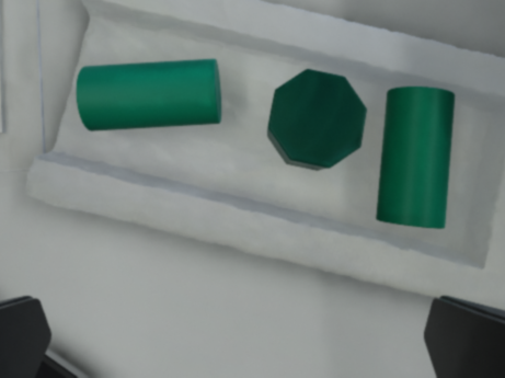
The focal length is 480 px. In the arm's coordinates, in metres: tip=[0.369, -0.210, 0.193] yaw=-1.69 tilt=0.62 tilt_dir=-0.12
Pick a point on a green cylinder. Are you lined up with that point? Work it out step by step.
Green cylinder: at (169, 104)
Going straight down, the gripper lands at: (252, 238)
Gap right in the image ≈ -0.035 m
Gap up in the image ≈ 0.057 m
Image right, in the arm's axes = (cos(yaw), sin(yaw)) = (cos(-1.69), sin(-1.69)) = (-0.119, -0.993)
Image up, in the arm's axes = (-sin(yaw), cos(yaw)) = (0.993, -0.119)
Move = gap right · image right + gap up · image up = -0.035 · (-0.119, -0.993) + 0.057 · (0.993, -0.119) = (0.061, 0.028) m
Goal = tip + move = (0.369, -0.210) + (0.061, 0.028) = (0.430, -0.182) m
Length of the move = √(0.061² + 0.028²) = 0.067 m
Lined up (within 0.02 m)? 0.067 ≥ 0.02, so no
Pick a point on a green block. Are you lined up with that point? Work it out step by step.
Green block: at (318, 137)
Going straight down, the gripper lands at: (252, 238)
Gap right in the image ≈ 0.026 m
Gap up in the image ≈ 0.042 m
Image right, in the arm's axes = (cos(yaw), sin(yaw)) = (cos(-1.69), sin(-1.69)) = (-0.119, -0.993)
Image up, in the arm's axes = (-sin(yaw), cos(yaw)) = (0.993, -0.119)
Move = gap right · image right + gap up · image up = 0.026 · (-0.119, -0.993) + 0.042 · (0.993, -0.119) = (0.039, -0.031) m
Goal = tip + move = (0.369, -0.210) + (0.039, -0.031) = (0.408, -0.241) m
Length of the move = √(0.039² + (-0.031)²) = 0.050 m
Lined up (within 0.02 m)? 0.050 ≥ 0.02, so no
